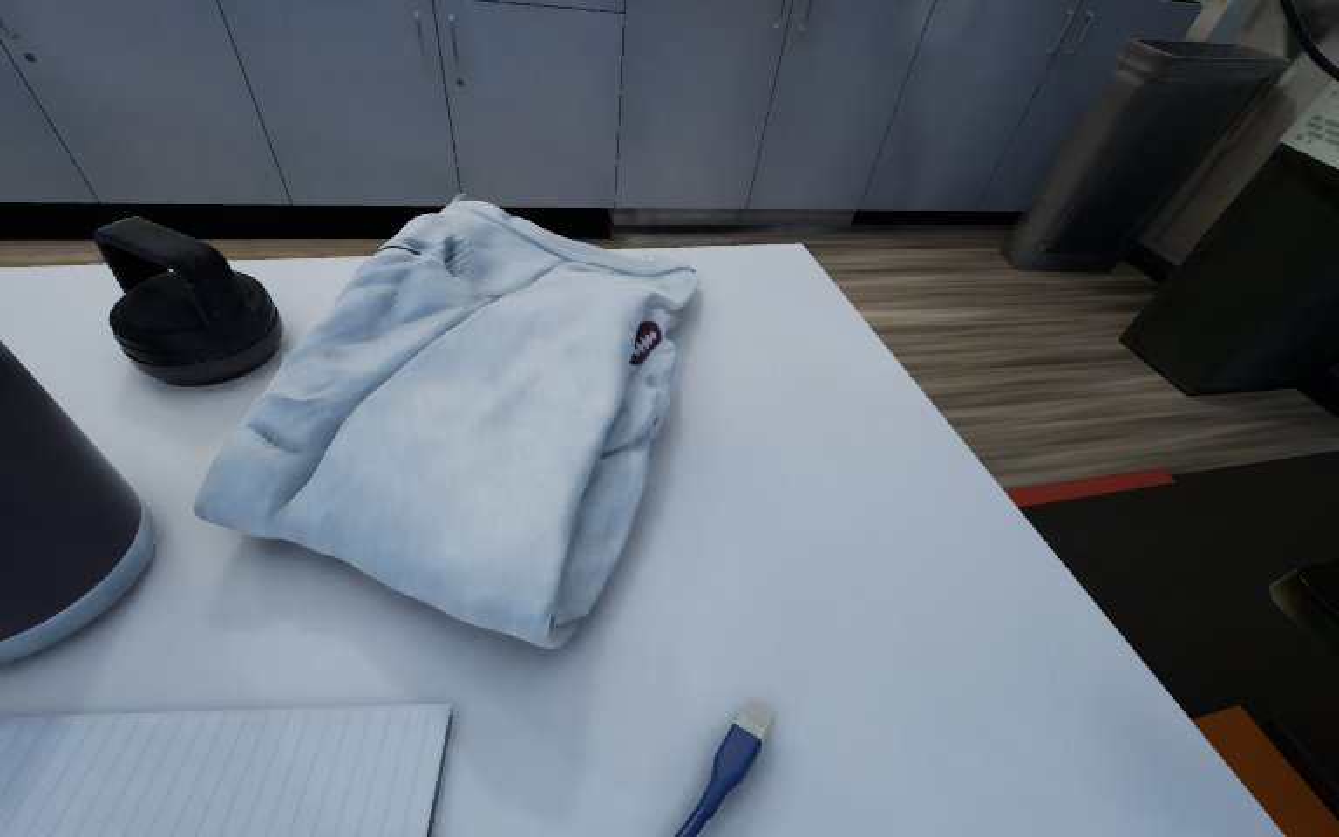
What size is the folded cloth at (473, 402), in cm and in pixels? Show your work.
Real size ≈ 16.9 cm
Edge pixels: (303, 336), (648, 470)
Size in the image = √((648 - 303)² + (470 - 336)²) = 370 px
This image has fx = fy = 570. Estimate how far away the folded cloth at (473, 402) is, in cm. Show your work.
Depth = focal length × real size / size in the image = 570 × 16.9 / 370 = 26.0 cm
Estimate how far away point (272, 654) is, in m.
0.231
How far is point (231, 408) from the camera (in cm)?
31.7
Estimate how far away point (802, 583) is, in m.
0.282
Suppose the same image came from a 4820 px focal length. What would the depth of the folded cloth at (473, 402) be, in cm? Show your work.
Depth = focal length × real size / size in the image = 4820 × 16.9 / 370 = 220.2 cm
